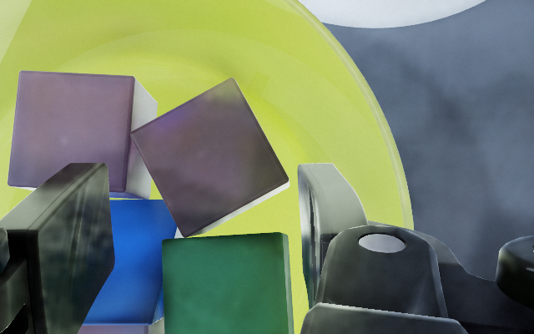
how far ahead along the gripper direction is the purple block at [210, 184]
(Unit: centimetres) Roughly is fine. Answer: Approx. 1 centimeter
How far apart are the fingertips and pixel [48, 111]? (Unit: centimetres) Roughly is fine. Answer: Approx. 4 centimeters
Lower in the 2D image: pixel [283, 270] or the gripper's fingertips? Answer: Pixel [283, 270]
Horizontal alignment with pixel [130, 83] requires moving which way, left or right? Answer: Left
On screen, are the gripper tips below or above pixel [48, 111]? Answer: Below
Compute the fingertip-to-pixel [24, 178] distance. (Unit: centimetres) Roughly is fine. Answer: Approx. 4 centimeters
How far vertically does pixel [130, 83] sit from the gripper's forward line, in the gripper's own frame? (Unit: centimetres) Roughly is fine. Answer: 2 centimeters up
